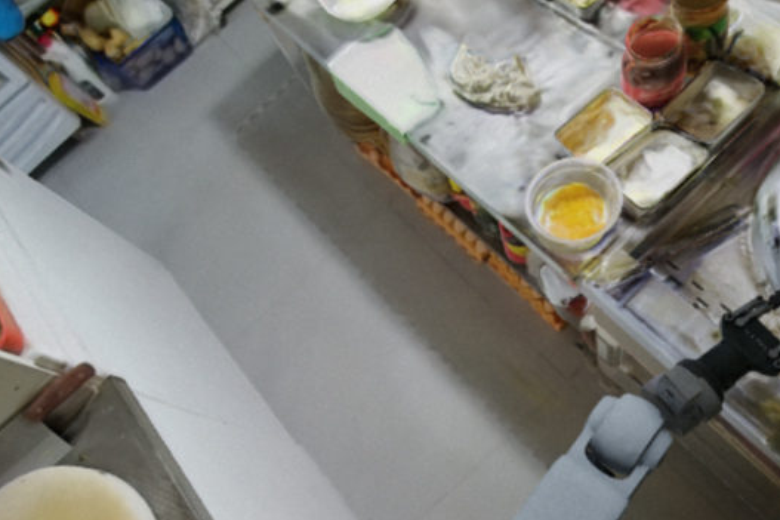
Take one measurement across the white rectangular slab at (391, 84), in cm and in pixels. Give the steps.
True size ≈ 14.4 cm
Edges: (364, 112), (417, 59)
Size in the image = √((417 - 364)² + (112 - 59)²) = 75 px
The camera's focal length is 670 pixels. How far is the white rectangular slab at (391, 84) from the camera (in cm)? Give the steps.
Distance from the camera = focal length × true size / size in the image = 670 × 14.4 / 75 = 128.6 cm
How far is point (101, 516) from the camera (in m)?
1.02
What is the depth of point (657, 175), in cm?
104.5
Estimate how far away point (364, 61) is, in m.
1.31
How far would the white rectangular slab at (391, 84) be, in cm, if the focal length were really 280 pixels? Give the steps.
Distance from the camera = focal length × true size / size in the image = 280 × 14.4 / 75 = 53.8 cm
